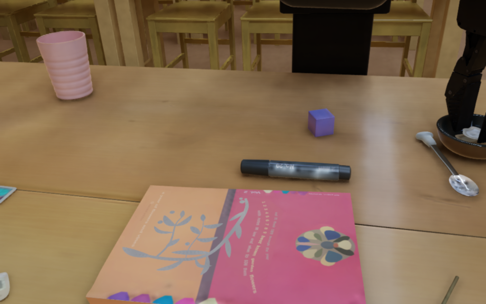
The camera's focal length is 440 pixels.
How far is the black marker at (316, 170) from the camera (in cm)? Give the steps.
Physical span ≈ 9.7 cm
Opposite edges: (268, 168), (351, 173)
Span in pixels = √((351 − 268)² + (173 − 168)²) = 83 px
Depth = focal length × physical span / span in pixels = 440 × 9.7 / 83 = 51.4 cm
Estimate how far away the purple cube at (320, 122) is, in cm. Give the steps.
Physical span ≈ 3.8 cm
Opposite edges: (319, 109), (322, 135)
Span in pixels = √((322 − 319)² + (135 − 109)²) = 26 px
Depth = focal length × physical span / span in pixels = 440 × 3.8 / 26 = 64.3 cm
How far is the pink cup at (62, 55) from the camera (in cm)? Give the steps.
Physical span ≈ 12.4 cm
Opposite edges: (59, 31), (69, 100)
Span in pixels = √((69 − 59)² + (100 − 31)²) = 70 px
Depth = focal length × physical span / span in pixels = 440 × 12.4 / 70 = 77.9 cm
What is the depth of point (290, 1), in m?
0.650
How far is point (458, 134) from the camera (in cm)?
58.4
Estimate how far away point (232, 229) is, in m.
0.425
